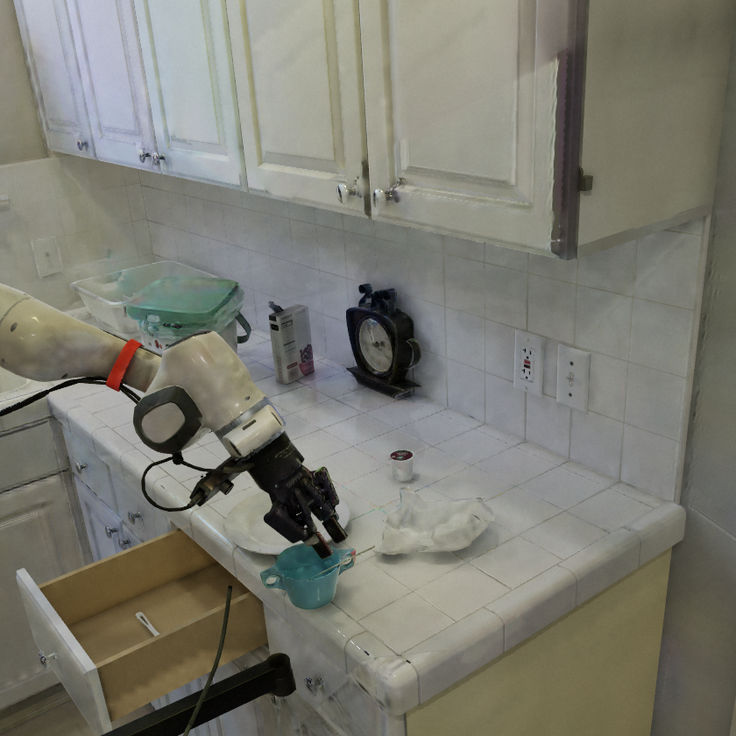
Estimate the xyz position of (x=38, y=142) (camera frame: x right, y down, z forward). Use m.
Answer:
(-0.967, -0.657, 2.570)

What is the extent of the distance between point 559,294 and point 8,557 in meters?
1.507

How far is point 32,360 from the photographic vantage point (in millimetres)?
1190

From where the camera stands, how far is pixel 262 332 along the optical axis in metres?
2.408

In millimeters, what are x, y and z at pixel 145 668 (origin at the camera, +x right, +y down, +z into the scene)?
(-354, 477, 1328)

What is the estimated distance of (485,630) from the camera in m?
1.173

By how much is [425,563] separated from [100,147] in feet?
4.750

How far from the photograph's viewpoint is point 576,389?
5.054ft

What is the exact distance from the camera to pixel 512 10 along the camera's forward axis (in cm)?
106.3

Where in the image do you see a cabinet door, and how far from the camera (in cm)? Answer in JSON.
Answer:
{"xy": [325, 124], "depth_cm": 141.8}

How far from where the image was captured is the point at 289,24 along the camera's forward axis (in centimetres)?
142.2

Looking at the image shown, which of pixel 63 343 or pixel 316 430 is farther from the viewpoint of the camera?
pixel 316 430

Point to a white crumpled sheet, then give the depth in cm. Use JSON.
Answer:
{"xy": [428, 533], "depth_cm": 136.7}

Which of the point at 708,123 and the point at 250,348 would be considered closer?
the point at 708,123

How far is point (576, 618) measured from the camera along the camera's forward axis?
1341mm

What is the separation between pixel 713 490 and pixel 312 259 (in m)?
1.102

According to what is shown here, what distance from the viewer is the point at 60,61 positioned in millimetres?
2262

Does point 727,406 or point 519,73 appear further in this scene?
point 727,406

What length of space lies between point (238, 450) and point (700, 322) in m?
0.725

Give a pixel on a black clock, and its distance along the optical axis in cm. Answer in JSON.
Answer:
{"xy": [379, 338], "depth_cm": 190.4}
